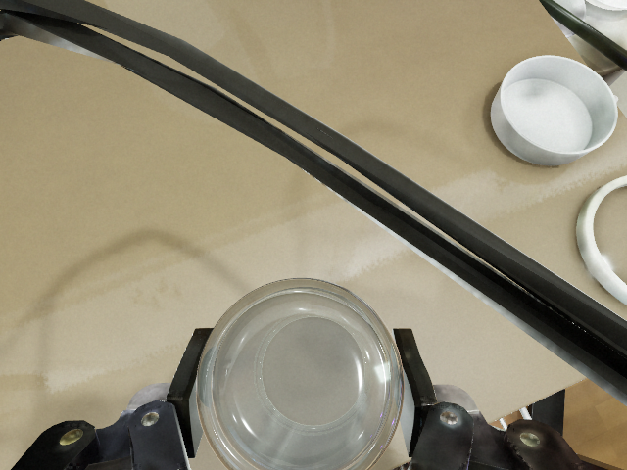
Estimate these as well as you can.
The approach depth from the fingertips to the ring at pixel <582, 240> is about 10 cm.
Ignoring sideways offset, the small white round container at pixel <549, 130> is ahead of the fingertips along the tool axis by 16 cm.
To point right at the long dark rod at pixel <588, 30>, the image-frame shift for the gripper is up.
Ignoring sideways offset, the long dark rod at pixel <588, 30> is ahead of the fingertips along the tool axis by 30 cm.
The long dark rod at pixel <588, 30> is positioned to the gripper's right.
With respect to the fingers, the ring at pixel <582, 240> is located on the right.
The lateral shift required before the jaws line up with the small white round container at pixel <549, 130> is 17 cm right.
